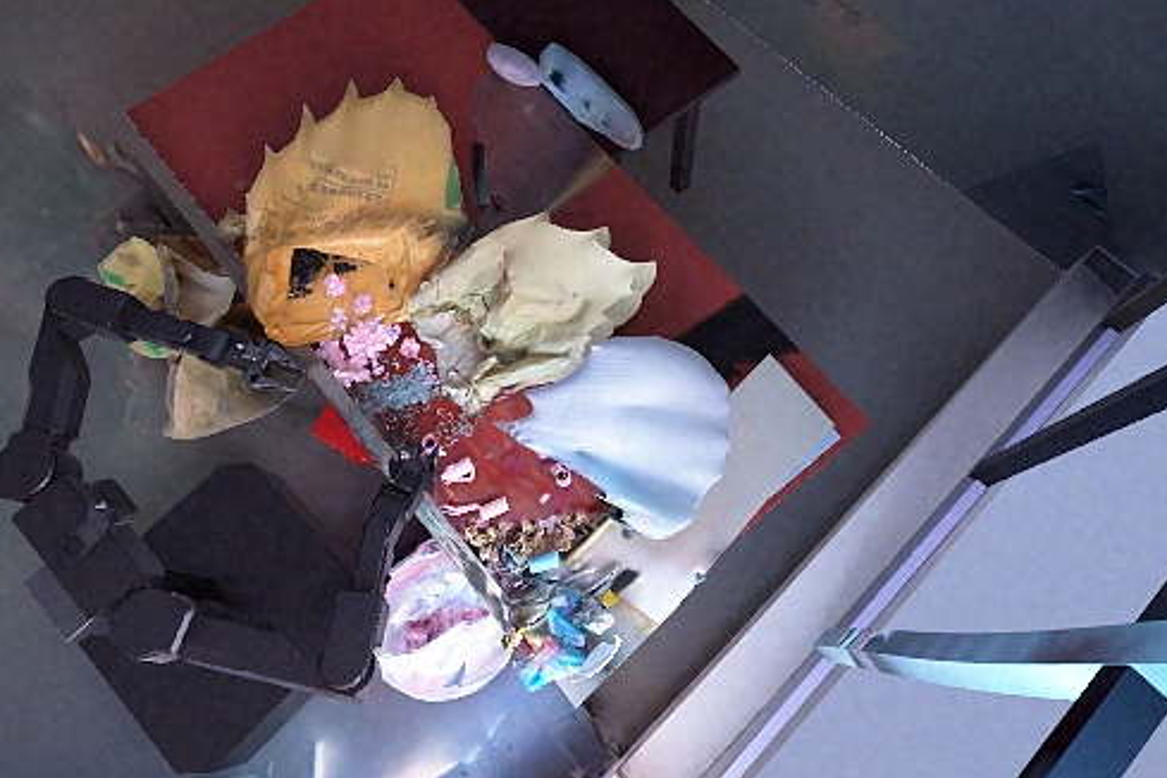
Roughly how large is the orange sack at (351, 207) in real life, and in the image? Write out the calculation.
Actual size ≈ 51.5 cm
Edges: (248, 234), (459, 181)
Size in the image = √((459 − 248)² + (234 − 181)²) = 218 px
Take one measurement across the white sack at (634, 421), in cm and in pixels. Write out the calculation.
Actual size ≈ 35.9 cm
Edges: (573, 370), (711, 484)
Size in the image = √((711 − 573)² + (484 − 370)²) = 179 px
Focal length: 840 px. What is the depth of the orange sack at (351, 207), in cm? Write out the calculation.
Distance from the camera = focal length × actual size / size in the image = 840 × 51.5 / 218 = 198.4 cm
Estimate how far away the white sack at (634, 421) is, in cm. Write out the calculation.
Distance from the camera = focal length × actual size / size in the image = 840 × 35.9 / 179 = 168.5 cm
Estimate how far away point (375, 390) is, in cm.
194.8
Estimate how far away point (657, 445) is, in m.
1.65
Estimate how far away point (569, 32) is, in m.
2.31
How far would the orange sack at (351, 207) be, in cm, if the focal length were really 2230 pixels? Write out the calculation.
Distance from the camera = focal length × actual size / size in the image = 2230 × 51.5 / 218 = 526.8 cm
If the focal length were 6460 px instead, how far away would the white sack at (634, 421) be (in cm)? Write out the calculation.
Distance from the camera = focal length × actual size / size in the image = 6460 × 35.9 / 179 = 1295.6 cm
